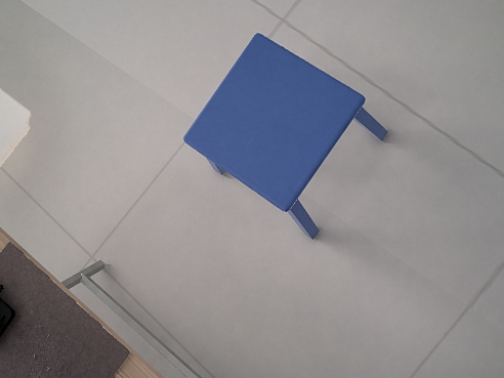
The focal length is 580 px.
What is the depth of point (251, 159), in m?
1.18
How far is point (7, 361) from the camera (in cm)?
94.7
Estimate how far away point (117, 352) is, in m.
0.91
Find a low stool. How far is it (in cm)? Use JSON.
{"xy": [249, 128], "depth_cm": 118.8}
